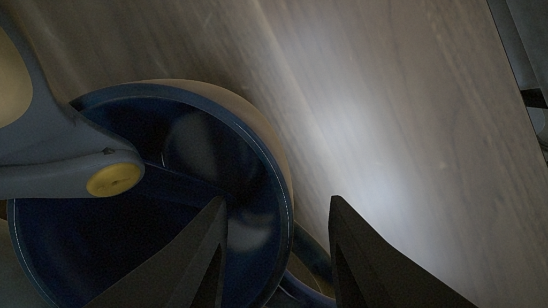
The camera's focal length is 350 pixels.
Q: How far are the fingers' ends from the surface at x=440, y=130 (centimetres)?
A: roughly 13.2 cm
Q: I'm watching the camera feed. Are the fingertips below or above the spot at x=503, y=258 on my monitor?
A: The fingertips appear above the spot at x=503, y=258 in the picture.
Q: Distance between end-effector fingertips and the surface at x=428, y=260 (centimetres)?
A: I estimate 14.9 cm.
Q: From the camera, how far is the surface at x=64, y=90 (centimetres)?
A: The surface at x=64, y=90 sits about 19.8 cm away.
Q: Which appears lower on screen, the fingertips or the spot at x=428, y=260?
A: The spot at x=428, y=260 is lower in the camera image.
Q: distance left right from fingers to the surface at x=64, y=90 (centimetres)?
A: Around 11.9 cm left.
